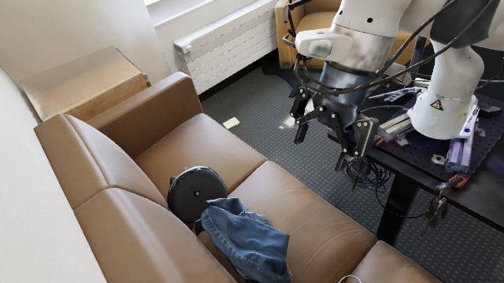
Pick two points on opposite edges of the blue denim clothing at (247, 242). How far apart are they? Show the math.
True size: about 33.9 cm
Endpoints: (206, 209), (289, 275)
Apparent size = sqrt((289 - 206)^2 + (275 - 209)^2) = 106 px
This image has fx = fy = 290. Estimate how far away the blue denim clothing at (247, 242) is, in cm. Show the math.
Depth = focal length * true size / apparent size = 290 * 33.9 / 106 = 92.7 cm
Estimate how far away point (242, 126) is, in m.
2.301
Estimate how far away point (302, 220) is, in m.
1.114
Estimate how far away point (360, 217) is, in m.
1.614
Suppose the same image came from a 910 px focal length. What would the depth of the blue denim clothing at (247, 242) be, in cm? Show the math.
Depth = focal length * true size / apparent size = 910 * 33.9 / 106 = 291.0 cm
